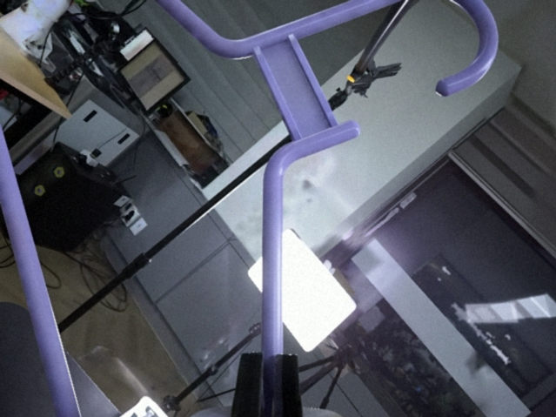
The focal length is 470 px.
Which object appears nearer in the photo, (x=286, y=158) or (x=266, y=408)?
(x=266, y=408)

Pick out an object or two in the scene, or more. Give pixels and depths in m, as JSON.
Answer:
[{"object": "purple clothes hanger", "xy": [300, 115], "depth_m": 0.180}, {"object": "clothes rack", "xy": [141, 263], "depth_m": 1.296}]

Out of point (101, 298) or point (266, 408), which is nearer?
point (266, 408)

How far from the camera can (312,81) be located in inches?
7.16

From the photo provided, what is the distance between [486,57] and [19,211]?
183 mm

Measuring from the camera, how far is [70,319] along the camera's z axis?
130.7 centimetres

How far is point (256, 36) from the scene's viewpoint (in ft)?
0.611

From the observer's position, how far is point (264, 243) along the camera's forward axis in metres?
0.164

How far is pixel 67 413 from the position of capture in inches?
5.88

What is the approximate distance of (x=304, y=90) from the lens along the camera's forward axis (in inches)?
7.20

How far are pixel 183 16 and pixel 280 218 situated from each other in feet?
0.300

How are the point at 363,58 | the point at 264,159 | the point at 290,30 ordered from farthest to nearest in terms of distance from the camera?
the point at 264,159 → the point at 363,58 → the point at 290,30

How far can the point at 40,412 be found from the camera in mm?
681

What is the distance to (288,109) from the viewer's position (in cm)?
17.9

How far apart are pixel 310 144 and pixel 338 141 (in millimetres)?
11

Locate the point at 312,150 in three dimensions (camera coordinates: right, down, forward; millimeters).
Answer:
(13, -21, 174)

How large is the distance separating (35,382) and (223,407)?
0.714 metres

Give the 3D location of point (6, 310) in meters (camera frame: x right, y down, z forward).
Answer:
(-0.446, 0.167, 0.776)
